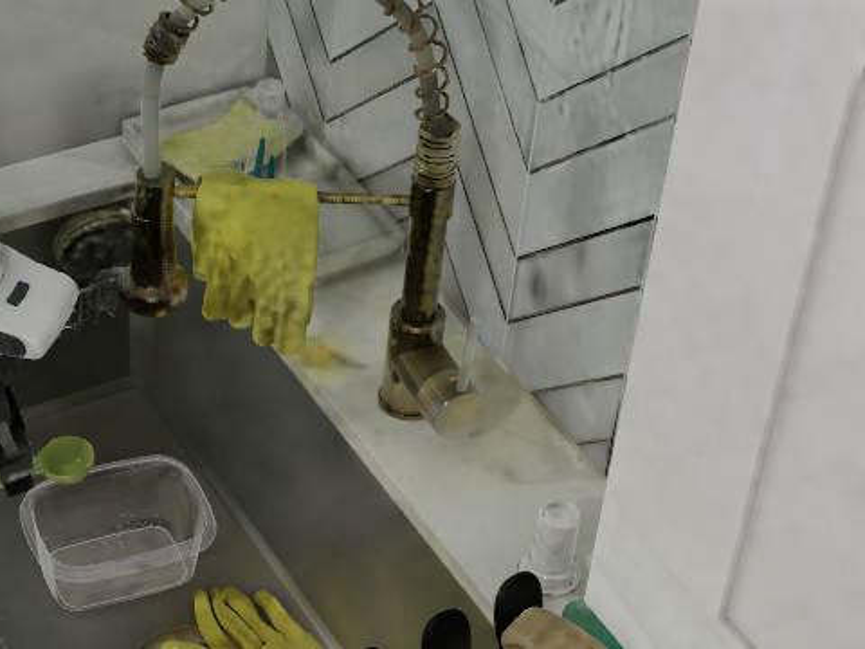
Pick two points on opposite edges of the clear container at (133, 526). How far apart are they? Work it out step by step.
Real size ~ 15.6 cm
Edges: (34, 554), (210, 506)
Size in the image = sqrt((210 - 34)**2 + (554 - 506)**2) = 182 px
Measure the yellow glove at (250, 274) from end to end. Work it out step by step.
Real size ~ 11.8 cm
Edges: (246, 328), (260, 178)
Size in the image = sqrt((260 - 246)**2 + (328 - 178)**2) = 151 px
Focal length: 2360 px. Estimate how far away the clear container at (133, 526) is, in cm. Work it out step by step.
Distance from the camera = focal length * real size / size in the image = 2360 * 15.6 / 182 = 202.3 cm
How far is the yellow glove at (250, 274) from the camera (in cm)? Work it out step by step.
Distance from the camera = focal length * real size / size in the image = 2360 * 11.8 / 151 = 184.4 cm
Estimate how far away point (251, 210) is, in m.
1.727
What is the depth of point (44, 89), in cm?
204.6
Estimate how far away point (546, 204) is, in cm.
177.7
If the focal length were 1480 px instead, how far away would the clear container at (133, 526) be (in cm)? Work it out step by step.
Distance from the camera = focal length * real size / size in the image = 1480 * 15.6 / 182 = 126.9 cm
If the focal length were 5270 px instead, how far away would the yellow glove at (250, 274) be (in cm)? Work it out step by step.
Distance from the camera = focal length * real size / size in the image = 5270 * 11.8 / 151 = 411.8 cm
